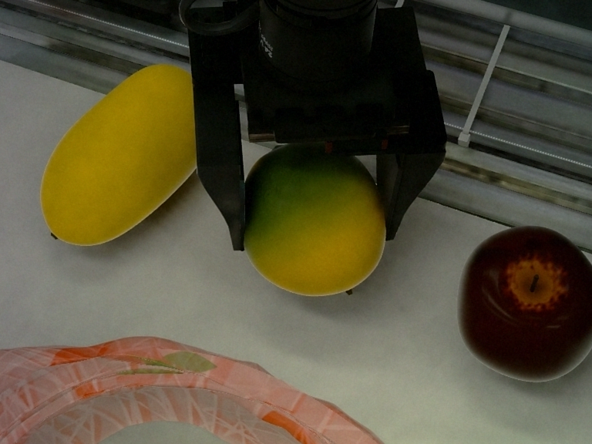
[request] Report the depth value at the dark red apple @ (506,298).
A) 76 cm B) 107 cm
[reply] A) 76 cm
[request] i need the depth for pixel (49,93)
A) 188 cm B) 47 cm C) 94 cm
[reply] C) 94 cm
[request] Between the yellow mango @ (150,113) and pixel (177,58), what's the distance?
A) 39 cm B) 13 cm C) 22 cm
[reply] B) 13 cm
